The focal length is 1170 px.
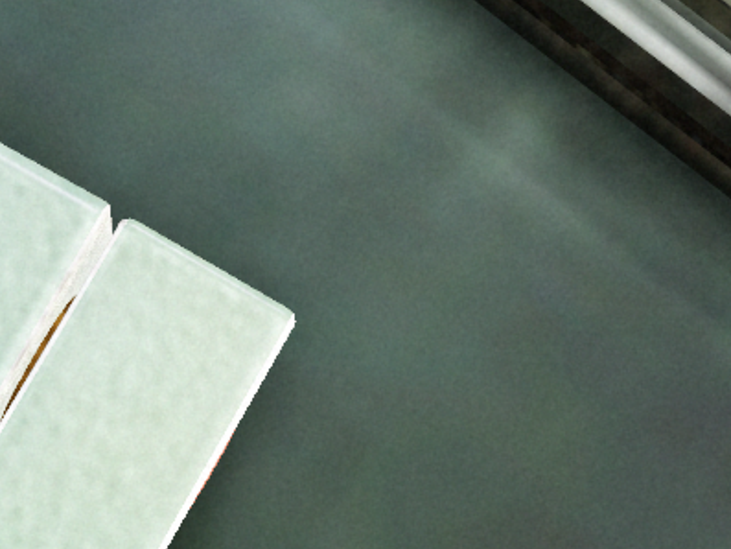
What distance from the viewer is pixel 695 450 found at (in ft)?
0.557

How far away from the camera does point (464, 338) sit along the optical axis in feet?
0.546

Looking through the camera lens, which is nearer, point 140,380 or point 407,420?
point 140,380

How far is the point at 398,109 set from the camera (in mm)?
169

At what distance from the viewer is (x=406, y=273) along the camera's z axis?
16.6 centimetres

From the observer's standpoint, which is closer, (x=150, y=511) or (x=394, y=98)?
(x=150, y=511)

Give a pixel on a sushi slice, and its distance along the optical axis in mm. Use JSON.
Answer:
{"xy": [85, 420], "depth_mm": 120}

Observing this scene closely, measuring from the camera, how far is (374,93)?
169 mm

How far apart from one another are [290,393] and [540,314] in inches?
1.47

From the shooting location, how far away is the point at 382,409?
163 mm

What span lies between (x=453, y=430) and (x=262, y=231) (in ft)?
0.126

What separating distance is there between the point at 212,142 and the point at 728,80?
6.9 centimetres

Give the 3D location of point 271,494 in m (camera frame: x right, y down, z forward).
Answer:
(-0.013, 0.030, 0.159)

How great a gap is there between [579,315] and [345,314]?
0.110ft

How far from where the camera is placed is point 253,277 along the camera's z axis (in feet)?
0.533

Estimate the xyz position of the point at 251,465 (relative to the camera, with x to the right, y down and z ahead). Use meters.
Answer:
(-0.016, 0.026, 0.159)

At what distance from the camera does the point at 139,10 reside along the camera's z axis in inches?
6.47
